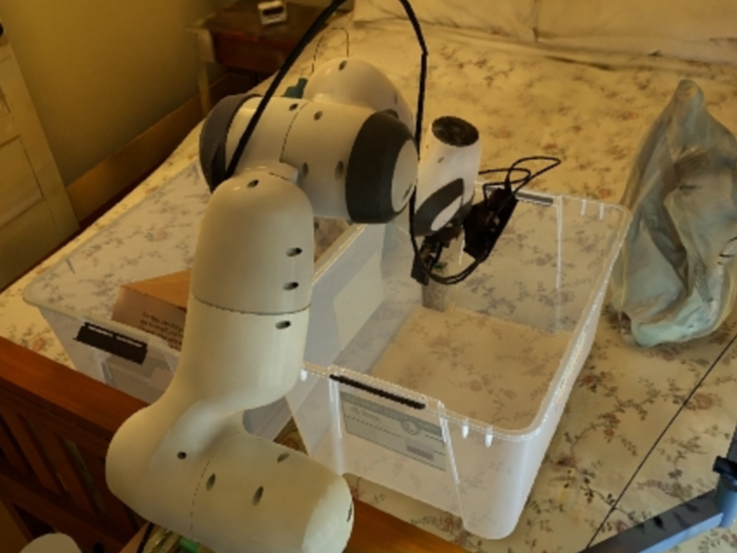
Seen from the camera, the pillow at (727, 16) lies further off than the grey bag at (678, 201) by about 0.77 m.
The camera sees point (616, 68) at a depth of 2.11 m.
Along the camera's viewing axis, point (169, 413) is 0.69 m out.
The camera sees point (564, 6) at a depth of 2.19 m.
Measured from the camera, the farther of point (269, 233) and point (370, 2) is point (370, 2).
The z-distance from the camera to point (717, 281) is 1.23 m.
